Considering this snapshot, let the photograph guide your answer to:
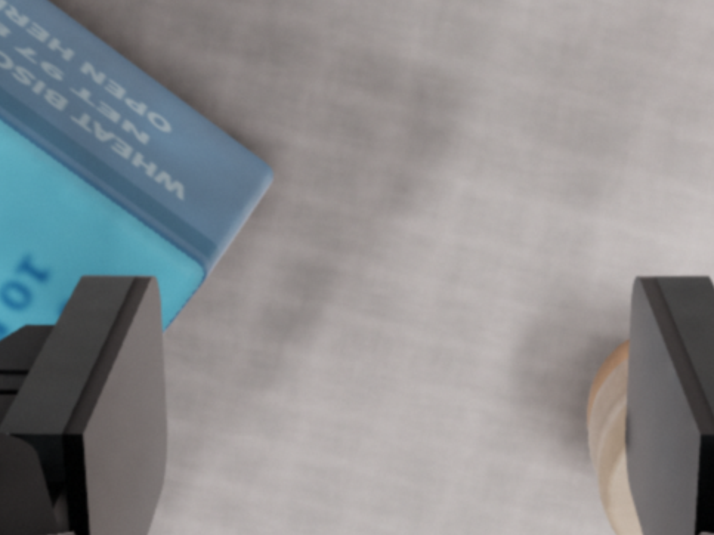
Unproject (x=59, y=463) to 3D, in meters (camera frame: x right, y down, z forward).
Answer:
(-0.022, 0.015, 0.133)

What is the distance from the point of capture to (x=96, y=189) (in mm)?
191

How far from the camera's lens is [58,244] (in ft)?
0.63

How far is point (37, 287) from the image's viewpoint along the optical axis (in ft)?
0.64

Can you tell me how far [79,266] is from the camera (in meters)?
0.19

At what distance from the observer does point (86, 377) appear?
142 mm

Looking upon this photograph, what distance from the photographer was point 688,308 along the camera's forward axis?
6.08 inches

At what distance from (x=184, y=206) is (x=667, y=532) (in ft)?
0.26

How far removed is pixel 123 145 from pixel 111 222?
1.7 cm

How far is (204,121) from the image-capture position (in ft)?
0.76

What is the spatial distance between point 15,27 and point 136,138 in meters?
0.02

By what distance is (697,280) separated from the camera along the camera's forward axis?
0.528 feet

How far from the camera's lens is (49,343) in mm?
149

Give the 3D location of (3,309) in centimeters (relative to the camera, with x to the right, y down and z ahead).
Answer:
(-3.9, 0.5, 19.5)

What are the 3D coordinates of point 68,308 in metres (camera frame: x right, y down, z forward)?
(-0.026, 0.004, 0.156)

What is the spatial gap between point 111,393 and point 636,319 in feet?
0.17
